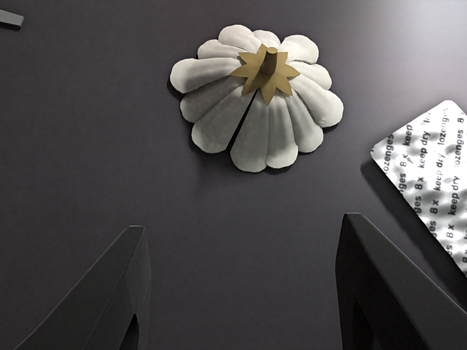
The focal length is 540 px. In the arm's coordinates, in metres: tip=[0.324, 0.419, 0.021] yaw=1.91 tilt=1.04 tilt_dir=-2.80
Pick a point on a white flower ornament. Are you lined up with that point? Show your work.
White flower ornament: pixel (294, 105)
Going straight down, the gripper lands at: (239, 303)
Offset right in the picture ≈ 0.019 m
Offset up in the picture ≈ 0.065 m
Picture right, in the arm's axes = (cos(yaw), sin(yaw)) = (cos(1.91), sin(1.91)) = (-0.333, 0.943)
Picture up, in the arm's axes = (-sin(yaw), cos(yaw)) = (-0.943, -0.333)
Move = offset right × picture right + offset up × picture up = 0.019 × (-0.333, 0.943) + 0.065 × (-0.943, -0.333) = (-0.068, -0.004) m
Target = tip + move = (0.324, 0.419) + (-0.068, -0.004) = (0.256, 0.415) m
Length of the move = √((-0.068)² + (-0.004)²) = 0.068 m
Lined up (within 0.02 m)? 0.068 ≥ 0.02, so no
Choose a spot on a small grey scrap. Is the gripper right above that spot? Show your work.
Small grey scrap: pixel (8, 19)
Going straight down, the gripper lands at: (239, 303)
Offset right in the picture ≈ -0.092 m
Offset up in the picture ≈ 0.111 m
Picture right, in the arm's axes = (cos(yaw), sin(yaw)) = (cos(1.91), sin(1.91)) = (-0.333, 0.943)
Picture up, in the arm's axes = (-sin(yaw), cos(yaw)) = (-0.943, -0.333)
Move = offset right × picture right + offset up × picture up = -0.092 × (-0.333, 0.943) + 0.111 × (-0.943, -0.333) = (-0.074, -0.124) m
Target = tip + move = (0.324, 0.419) + (-0.074, -0.124) = (0.250, 0.295) m
Length of the move = √((-0.074)² + (-0.124)²) = 0.144 m
Lined up (within 0.02 m)? 0.144 ≥ 0.02, so no
